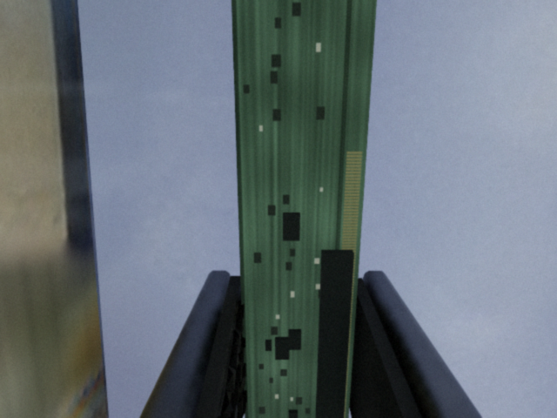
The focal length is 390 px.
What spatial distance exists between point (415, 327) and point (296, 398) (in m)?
0.03

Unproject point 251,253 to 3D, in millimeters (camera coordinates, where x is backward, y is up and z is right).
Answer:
(-63, -7, -4)

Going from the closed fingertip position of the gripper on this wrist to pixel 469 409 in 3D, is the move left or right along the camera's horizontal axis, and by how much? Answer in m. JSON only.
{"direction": "right", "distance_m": 0.017}

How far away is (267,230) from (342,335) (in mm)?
22

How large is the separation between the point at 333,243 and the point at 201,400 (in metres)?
0.03

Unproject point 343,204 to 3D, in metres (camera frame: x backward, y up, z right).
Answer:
(-0.060, 0.001, 0.010)

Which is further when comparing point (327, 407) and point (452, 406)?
point (327, 407)

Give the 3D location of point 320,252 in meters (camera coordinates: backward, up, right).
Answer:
(-0.063, -0.007, 0.007)

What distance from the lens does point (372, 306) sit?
0.202 feet

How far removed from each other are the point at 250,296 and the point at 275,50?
3.9 cm

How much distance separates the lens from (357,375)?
0.214 ft

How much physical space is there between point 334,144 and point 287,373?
1.63 inches

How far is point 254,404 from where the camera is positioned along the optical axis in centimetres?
7.2

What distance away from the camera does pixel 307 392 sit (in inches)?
2.79

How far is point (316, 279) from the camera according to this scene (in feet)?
0.21

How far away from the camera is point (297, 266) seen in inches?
2.49

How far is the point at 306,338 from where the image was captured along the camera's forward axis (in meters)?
0.07

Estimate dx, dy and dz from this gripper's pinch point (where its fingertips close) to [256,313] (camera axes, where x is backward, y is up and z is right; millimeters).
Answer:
(9, 6, -7)

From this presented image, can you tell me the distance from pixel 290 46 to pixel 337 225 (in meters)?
0.03

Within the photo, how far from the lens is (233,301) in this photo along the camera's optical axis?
6.2 cm

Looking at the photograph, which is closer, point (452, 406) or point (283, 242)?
point (452, 406)

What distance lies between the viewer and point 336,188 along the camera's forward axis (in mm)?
59

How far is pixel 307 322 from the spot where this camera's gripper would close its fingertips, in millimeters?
10

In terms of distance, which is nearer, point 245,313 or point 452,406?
point 452,406
